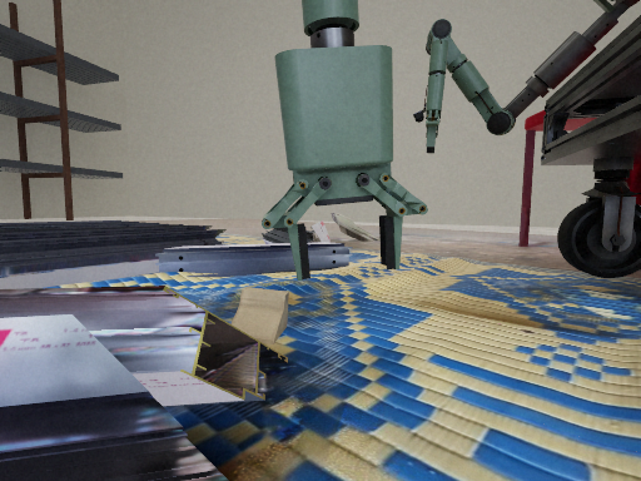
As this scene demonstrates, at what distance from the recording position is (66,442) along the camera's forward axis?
0.12 metres

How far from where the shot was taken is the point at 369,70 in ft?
0.91

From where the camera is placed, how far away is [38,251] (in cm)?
53.3

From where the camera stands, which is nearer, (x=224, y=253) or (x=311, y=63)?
(x=311, y=63)

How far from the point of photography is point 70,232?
60.0 centimetres

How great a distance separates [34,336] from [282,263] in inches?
21.71

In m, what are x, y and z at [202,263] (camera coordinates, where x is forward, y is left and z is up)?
(0.625, 0.217, -0.042)

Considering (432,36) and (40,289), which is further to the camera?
(432,36)

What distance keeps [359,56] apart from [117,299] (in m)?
0.25

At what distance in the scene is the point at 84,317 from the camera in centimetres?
22.3

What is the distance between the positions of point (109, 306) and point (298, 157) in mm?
177

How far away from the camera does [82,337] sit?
136 millimetres

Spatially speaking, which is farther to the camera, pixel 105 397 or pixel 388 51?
pixel 388 51

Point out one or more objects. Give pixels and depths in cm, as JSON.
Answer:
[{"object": "grey aluminium profile", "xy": [261, 256], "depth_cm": 66.6}]

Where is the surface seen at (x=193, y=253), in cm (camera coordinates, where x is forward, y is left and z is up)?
(61.3, 22.8, -2.4)

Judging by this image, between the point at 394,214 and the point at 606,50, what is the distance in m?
0.45

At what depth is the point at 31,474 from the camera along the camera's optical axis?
14.7cm

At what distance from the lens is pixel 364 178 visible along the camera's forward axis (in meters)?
0.30
